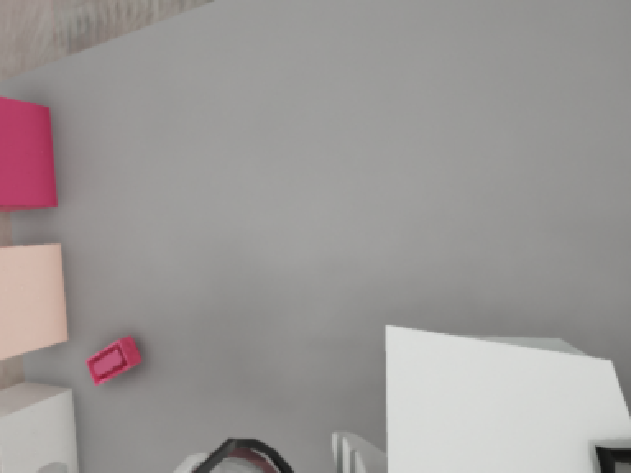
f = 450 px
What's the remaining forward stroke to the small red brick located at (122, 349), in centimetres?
~10.2 centimetres.
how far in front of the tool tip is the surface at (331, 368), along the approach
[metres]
~0.056 metres.
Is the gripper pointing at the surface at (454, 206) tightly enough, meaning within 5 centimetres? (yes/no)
No.
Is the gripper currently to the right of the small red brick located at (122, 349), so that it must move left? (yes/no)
Yes.
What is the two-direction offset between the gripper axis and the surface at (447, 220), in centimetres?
6.5 centimetres right and 6.9 centimetres up.
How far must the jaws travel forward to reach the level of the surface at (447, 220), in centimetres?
~3.3 centimetres.
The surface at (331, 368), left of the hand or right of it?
Right.
